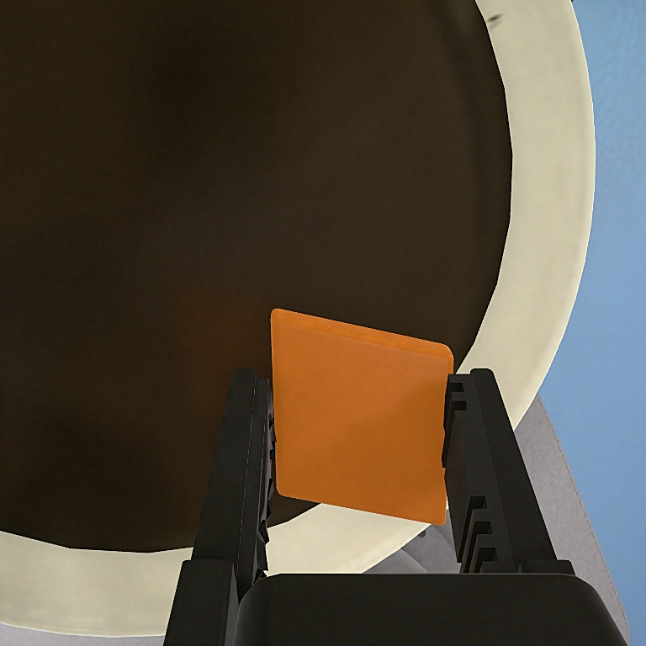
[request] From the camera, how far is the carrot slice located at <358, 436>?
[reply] 127 mm
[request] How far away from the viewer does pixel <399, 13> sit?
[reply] 168 mm
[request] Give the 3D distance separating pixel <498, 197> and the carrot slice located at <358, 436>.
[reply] 82 mm
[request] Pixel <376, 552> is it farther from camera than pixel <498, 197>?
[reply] no
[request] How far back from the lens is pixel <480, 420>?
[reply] 114 mm
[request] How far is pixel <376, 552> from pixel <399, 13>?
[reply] 116 mm
